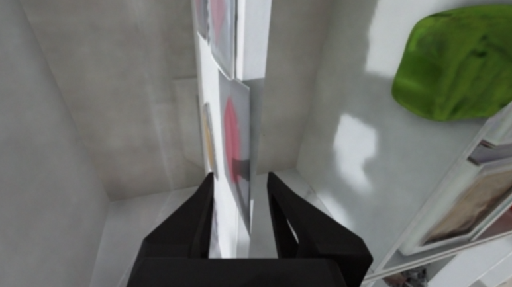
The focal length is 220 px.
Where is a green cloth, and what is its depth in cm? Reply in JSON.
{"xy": [473, 51], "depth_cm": 19.3}
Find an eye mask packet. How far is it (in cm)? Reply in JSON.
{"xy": [205, 116], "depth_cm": 31.7}
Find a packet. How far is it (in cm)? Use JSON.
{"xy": [231, 120], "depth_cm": 15.4}
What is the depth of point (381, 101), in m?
0.326
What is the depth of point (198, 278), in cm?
7.1
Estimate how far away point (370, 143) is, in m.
0.355
